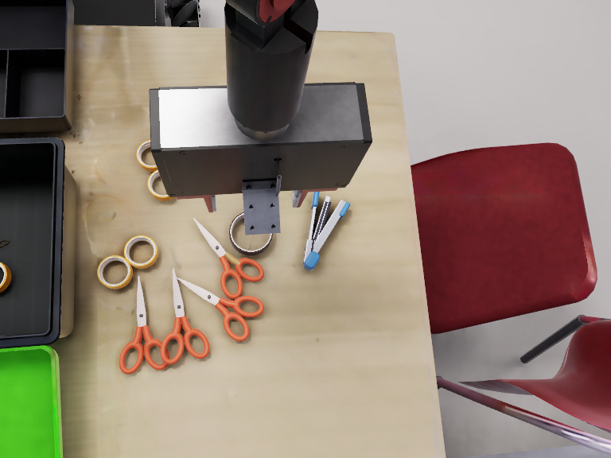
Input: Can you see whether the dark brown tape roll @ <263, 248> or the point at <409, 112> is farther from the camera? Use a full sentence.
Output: Between the dark brown tape roll @ <263, 248> and the point at <409, 112>, the one lying at greater depth is the point at <409, 112>.
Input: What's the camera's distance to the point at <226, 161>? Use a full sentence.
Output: The point at <226, 161> appears at a camera distance of 358 millimeters.
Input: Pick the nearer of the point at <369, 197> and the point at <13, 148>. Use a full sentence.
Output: Between the point at <13, 148> and the point at <369, 197>, the nearer to the camera turns out to be the point at <13, 148>.
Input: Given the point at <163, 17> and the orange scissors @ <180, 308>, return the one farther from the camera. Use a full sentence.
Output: Of the point at <163, 17> and the orange scissors @ <180, 308>, the one with the larger depth is the point at <163, 17>.
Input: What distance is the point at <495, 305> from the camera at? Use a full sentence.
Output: The depth of the point at <495, 305> is 948 millimeters.
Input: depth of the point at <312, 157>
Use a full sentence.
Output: The distance between the camera and the point at <312, 157> comes out to 367 millimeters.
